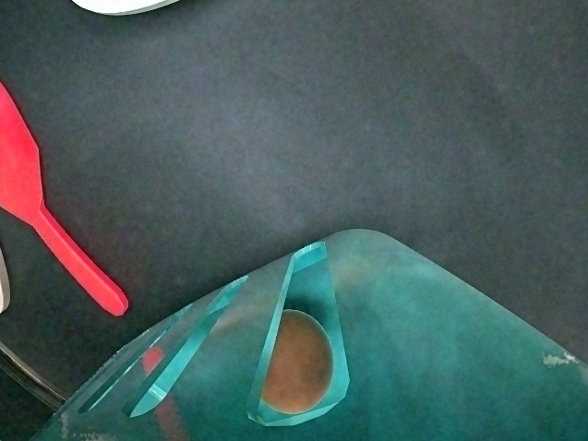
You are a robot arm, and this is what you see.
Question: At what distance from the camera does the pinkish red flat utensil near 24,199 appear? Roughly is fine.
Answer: About 0.10m.

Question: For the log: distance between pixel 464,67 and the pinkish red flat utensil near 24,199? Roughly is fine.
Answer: About 0.21m.

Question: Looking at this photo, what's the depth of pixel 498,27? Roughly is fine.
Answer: About 0.07m.

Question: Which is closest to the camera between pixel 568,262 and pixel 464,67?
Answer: Pixel 464,67.

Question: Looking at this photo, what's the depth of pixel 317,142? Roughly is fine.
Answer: About 0.10m.

